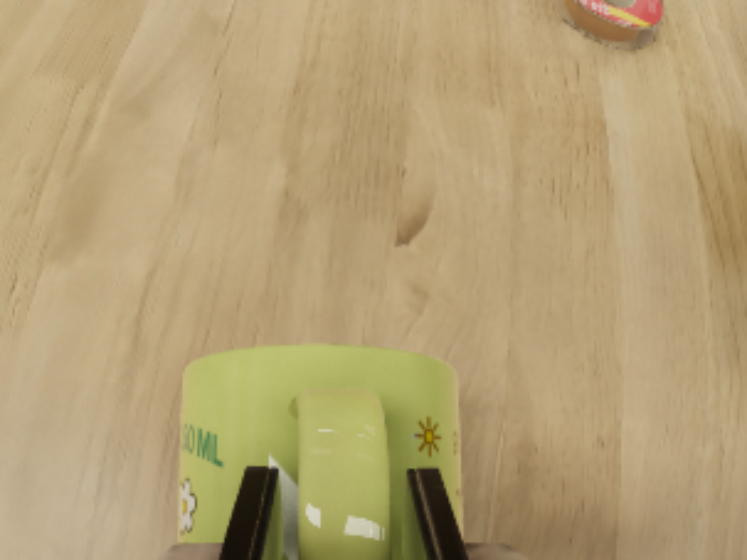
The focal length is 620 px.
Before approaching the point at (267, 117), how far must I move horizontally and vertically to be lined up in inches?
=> 1.4 to the left, then 3.7 up
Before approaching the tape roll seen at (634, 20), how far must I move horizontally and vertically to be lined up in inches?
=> 6.4 to the right, then 6.1 up
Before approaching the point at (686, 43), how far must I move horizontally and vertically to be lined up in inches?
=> 8.3 to the right, then 5.9 up
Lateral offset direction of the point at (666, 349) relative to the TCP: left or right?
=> right
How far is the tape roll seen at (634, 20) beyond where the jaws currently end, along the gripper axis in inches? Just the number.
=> 8.0
